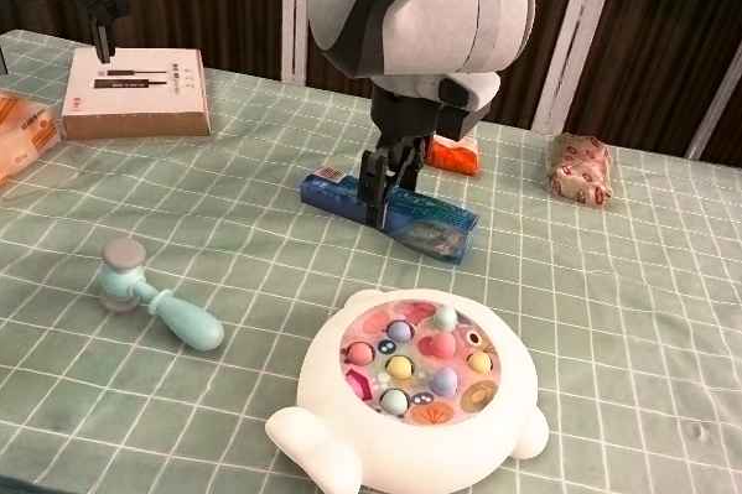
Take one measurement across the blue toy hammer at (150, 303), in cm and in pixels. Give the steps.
Real size: about 11.3 cm
Edge pixels: (101, 255), (196, 349)
Apparent size = sqrt((196 - 101)^2 + (349 - 255)^2) = 134 px
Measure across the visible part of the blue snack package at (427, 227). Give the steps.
Real size: about 6.7 cm
Edge pixels: (419, 252), (438, 199)
Apparent size = sqrt((438 - 419)^2 + (252 - 199)^2) = 56 px
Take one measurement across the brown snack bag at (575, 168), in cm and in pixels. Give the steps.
Real size: about 8.9 cm
Edge pixels: (547, 164), (609, 173)
Apparent size = sqrt((609 - 547)^2 + (173 - 164)^2) = 63 px
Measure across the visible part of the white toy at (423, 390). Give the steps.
Real size: about 20.9 cm
Edge pixels: (297, 404), (536, 378)
Apparent size = sqrt((536 - 297)^2 + (404 - 378)^2) = 240 px
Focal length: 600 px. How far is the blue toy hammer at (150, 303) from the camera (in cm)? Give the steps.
Distance = focal length * real size / apparent size = 600 * 11.3 / 134 = 50.6 cm
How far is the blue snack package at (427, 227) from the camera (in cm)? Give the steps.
Distance = focal length * real size / apparent size = 600 * 6.7 / 56 = 71.8 cm
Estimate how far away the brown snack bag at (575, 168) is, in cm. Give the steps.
Distance = focal length * real size / apparent size = 600 * 8.9 / 63 = 84.8 cm
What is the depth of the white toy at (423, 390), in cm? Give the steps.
Distance = focal length * real size / apparent size = 600 * 20.9 / 240 = 52.2 cm
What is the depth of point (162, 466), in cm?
45.3
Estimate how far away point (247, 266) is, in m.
0.635
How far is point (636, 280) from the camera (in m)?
0.725
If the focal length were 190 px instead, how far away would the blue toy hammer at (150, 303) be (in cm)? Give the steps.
Distance = focal length * real size / apparent size = 190 * 11.3 / 134 = 16.0 cm
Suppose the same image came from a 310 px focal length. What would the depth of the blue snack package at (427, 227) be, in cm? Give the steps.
Distance = focal length * real size / apparent size = 310 * 6.7 / 56 = 37.1 cm
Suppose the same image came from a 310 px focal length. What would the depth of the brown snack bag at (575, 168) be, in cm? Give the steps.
Distance = focal length * real size / apparent size = 310 * 8.9 / 63 = 43.8 cm
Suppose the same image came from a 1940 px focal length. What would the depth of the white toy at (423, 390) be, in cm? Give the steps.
Distance = focal length * real size / apparent size = 1940 * 20.9 / 240 = 168.9 cm
